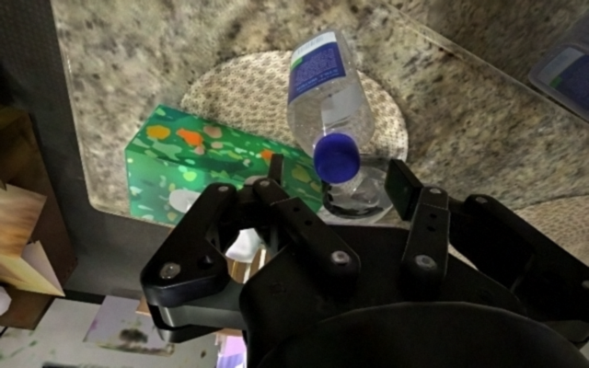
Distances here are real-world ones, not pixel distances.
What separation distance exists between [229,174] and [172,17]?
17.1cm

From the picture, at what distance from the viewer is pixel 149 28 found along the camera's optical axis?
0.275 metres

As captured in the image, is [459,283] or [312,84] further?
[312,84]

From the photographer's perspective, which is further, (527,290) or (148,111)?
(148,111)

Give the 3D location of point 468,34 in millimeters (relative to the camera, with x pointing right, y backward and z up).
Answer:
(254, -378, 217)

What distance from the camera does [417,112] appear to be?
34.0cm

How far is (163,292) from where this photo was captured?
0.233 feet

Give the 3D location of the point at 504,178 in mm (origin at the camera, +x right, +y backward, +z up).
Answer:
(341, -422, 8)

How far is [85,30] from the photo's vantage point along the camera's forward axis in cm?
27.8

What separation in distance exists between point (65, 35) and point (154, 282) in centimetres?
35.1

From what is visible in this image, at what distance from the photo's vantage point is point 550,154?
0.384m

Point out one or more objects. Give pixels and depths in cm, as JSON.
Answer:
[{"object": "bottle", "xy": [328, 100], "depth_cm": 17.8}]

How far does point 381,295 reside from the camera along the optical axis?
0.244ft

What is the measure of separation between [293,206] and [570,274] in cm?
9.0

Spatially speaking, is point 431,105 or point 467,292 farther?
point 431,105

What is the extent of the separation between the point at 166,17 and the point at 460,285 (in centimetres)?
33.1

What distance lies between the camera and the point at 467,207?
0.119 meters

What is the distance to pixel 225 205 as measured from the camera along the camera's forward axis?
10.9 centimetres
